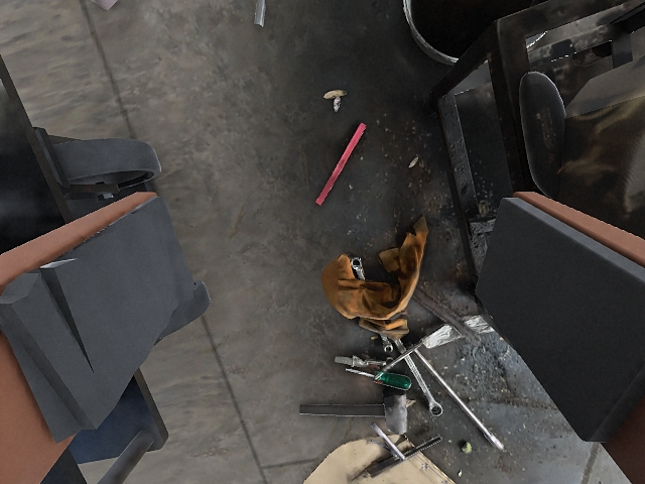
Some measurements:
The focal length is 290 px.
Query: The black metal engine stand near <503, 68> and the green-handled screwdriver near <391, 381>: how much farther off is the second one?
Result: 32.5 cm
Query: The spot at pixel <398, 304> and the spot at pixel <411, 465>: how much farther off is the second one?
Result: 9.7 cm
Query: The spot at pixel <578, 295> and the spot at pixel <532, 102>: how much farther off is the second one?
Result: 21.1 cm
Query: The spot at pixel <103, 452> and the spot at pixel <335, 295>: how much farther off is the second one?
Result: 24.1 cm
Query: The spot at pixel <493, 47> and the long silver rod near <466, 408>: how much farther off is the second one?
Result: 33.3 cm
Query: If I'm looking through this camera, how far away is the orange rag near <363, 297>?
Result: 56.3 cm
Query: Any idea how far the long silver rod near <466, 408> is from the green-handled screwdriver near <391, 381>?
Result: 17.2 cm
